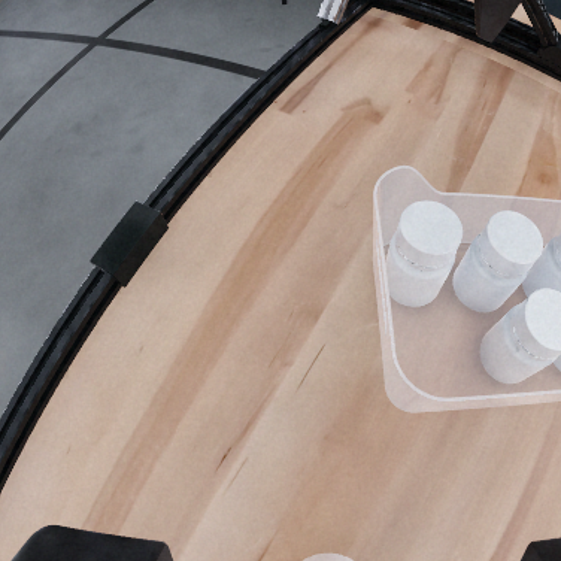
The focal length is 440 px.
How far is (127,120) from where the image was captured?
59.57 inches

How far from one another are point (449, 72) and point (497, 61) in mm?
75

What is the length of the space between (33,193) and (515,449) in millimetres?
1616

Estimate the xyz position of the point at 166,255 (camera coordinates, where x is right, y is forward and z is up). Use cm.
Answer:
(-8.8, 33.7, 2.1)

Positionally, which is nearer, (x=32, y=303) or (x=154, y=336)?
(x=154, y=336)

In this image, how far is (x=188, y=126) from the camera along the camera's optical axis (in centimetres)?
145.8

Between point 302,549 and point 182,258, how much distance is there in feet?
0.73

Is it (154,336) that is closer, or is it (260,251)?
(154,336)

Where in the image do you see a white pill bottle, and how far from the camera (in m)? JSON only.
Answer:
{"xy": [515, 367], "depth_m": 0.240}

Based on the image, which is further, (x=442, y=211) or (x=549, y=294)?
(x=442, y=211)

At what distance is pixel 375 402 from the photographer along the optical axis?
0.899 ft

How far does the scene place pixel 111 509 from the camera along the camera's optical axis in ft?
0.83

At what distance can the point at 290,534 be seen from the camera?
24.0 centimetres

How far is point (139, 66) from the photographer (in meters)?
1.67

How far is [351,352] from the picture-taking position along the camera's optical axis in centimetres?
29.0

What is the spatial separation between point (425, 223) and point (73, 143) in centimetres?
158.9

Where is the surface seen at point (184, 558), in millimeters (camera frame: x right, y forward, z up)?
(-65, 237, -174)

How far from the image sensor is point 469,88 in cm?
40.7
